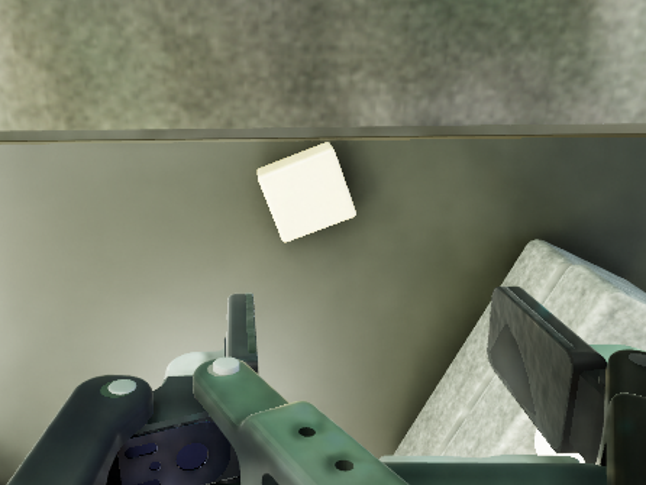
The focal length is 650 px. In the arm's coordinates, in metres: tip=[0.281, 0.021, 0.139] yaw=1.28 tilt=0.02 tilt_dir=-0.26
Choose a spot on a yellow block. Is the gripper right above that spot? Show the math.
Yellow block: pixel (310, 194)
Going straight down, the gripper lands at: (326, 219)
Error right in the picture ≈ -0.006 m
Error up in the picture ≈ 0.011 m
Picture right, in the arm's axes = (cos(yaw), sin(yaw)) = (cos(1.28), sin(1.28)) = (0.287, 0.958)
Picture up, in the arm's axes = (-sin(yaw), cos(yaw)) = (-0.958, 0.287)
Move = error right * picture right + error up * picture up = -0.006 * (0.287, 0.958) + 0.011 * (-0.958, 0.287) = (-0.012, -0.003) m
Target = tip + move = (0.281, 0.021) + (-0.012, -0.003) = (0.269, 0.018) m
Distance to move = sqrt((-0.012)^2 + (-0.003)^2) = 0.012 m
Lined up (within 0.02 m)? 0.012 < 0.02, so yes
